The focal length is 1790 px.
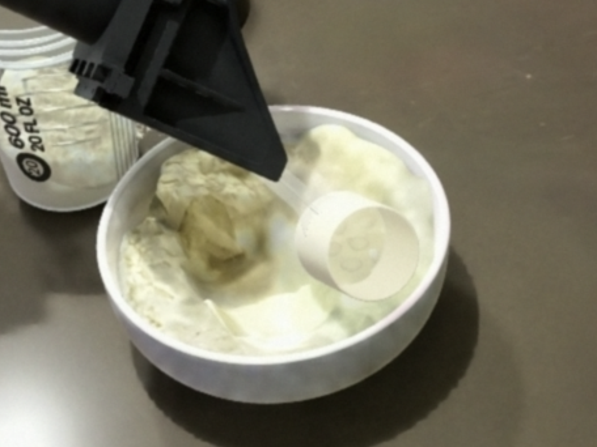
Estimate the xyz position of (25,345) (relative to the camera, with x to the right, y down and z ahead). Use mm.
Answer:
(-135, 60, 886)

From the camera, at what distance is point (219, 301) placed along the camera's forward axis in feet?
2.835

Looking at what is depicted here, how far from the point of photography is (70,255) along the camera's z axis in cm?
92.5

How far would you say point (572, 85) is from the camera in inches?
38.70

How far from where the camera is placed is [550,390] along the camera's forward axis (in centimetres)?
84.2

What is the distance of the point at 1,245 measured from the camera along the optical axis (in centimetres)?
93.4

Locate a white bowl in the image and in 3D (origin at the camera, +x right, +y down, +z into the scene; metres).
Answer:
(414, 311), at (0.052, 0.039, 0.799)

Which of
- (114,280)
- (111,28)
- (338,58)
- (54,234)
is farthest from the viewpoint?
(338,58)

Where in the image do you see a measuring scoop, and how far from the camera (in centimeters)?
[359, 233], 79.1 centimeters

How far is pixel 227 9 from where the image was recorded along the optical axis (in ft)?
2.548

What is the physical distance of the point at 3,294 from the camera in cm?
91.0

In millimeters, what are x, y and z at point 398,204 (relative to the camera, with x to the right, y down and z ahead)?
(48, -9, 856)

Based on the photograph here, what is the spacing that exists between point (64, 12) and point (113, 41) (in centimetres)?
2.7

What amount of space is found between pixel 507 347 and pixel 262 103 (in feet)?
0.575

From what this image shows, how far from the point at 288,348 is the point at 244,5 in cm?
27.7

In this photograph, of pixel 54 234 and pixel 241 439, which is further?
pixel 54 234

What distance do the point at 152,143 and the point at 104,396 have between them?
173 millimetres

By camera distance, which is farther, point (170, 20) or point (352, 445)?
point (352, 445)

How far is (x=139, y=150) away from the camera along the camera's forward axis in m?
0.974
